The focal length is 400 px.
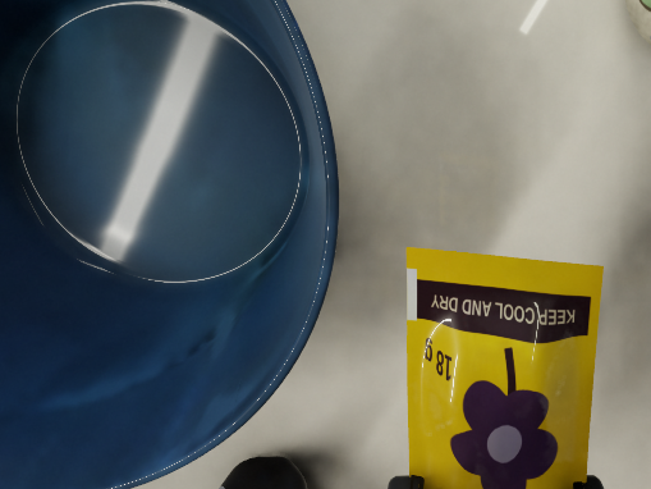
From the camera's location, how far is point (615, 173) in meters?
0.123

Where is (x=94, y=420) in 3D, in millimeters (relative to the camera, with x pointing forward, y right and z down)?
(158, -60, 49)

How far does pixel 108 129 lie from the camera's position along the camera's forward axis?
18.1cm

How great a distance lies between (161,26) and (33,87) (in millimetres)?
55

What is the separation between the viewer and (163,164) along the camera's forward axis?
0.179 m

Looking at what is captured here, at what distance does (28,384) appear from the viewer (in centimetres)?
17.2

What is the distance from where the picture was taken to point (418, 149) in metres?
0.146

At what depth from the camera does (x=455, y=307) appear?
0.235ft

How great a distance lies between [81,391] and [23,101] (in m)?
0.108

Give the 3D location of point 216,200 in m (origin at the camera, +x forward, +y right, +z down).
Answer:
(0.177, -0.036, -0.020)

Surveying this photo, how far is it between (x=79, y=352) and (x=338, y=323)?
0.085 meters

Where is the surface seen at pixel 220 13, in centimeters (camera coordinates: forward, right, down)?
(14.8, -3.3, -8.3)

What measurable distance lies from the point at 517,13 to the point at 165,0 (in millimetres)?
126

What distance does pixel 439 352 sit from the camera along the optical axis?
0.074m

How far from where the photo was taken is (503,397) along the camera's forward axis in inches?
2.69

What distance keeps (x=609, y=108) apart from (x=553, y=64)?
0.028 m

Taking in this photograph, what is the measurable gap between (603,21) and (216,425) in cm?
17.5

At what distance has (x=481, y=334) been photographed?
0.069 m
